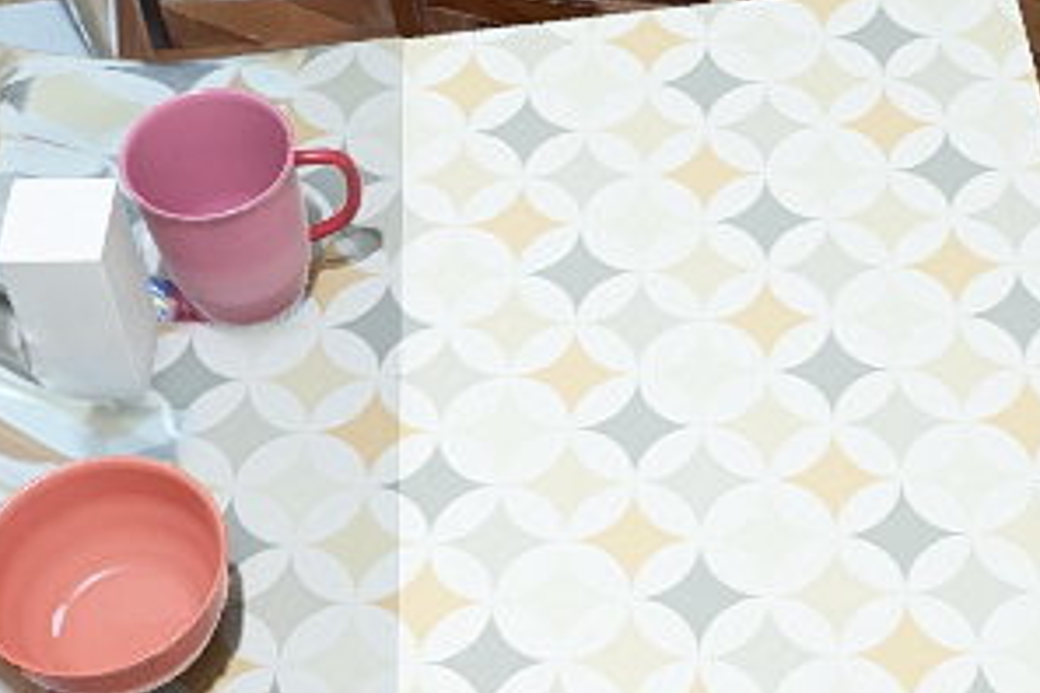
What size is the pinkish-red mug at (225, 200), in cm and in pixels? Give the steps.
True size: about 15.7 cm
Opposite edges: (129, 133), (309, 258)
Size in the image = sqrt((309 - 129)^2 + (258 - 133)^2) = 219 px
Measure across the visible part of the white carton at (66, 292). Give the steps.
True size: about 9.7 cm
Opposite edges: (14, 309), (143, 269)
Size in the image = sqrt((143 - 14)^2 + (309 - 269)^2) = 135 px
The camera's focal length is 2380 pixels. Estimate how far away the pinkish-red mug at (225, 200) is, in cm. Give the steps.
Depth = focal length * true size / size in the image = 2380 * 15.7 / 219 = 170.6 cm
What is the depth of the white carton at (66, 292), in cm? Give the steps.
Depth = focal length * true size / size in the image = 2380 * 9.7 / 135 = 171.0 cm
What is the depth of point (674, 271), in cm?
183.0
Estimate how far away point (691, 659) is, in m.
1.637
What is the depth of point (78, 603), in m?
1.658
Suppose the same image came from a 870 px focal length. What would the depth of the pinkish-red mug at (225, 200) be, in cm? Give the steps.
Depth = focal length * true size / size in the image = 870 * 15.7 / 219 = 62.4 cm
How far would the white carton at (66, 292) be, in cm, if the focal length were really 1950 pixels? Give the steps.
Depth = focal length * true size / size in the image = 1950 * 9.7 / 135 = 140.1 cm
